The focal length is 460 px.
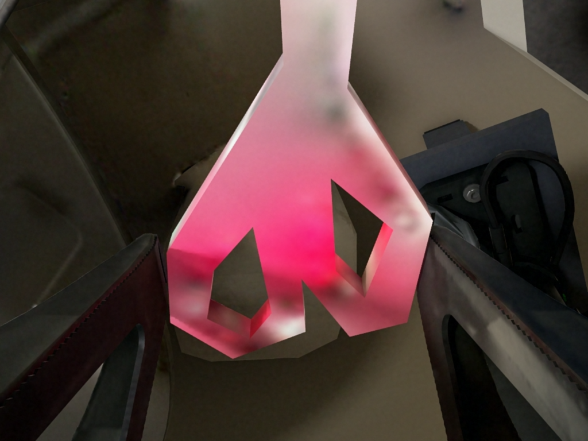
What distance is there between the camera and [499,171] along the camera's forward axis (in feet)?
0.94

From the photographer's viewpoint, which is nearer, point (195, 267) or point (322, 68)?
point (322, 68)

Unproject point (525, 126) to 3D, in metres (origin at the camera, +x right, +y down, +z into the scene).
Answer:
(0.143, -0.058, 0.281)

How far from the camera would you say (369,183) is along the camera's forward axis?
80 mm

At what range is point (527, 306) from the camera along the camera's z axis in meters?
0.06

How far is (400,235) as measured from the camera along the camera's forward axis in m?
0.09

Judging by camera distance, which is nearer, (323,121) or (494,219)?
(323,121)

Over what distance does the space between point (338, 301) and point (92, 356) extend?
0.173 feet

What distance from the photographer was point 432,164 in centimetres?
30.1

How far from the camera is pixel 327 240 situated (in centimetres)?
8.8

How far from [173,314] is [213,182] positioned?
0.04 meters

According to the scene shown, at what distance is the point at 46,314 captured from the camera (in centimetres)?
6.1

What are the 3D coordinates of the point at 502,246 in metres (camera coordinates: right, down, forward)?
(0.136, 0.017, 0.297)

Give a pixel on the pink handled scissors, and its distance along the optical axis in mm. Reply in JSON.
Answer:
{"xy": [274, 174], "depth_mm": 78}

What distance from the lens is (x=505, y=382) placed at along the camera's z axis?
21.9 centimetres

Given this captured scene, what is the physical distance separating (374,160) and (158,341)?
5.6 cm

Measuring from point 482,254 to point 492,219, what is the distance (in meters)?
0.23

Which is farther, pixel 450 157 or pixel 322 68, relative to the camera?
pixel 450 157
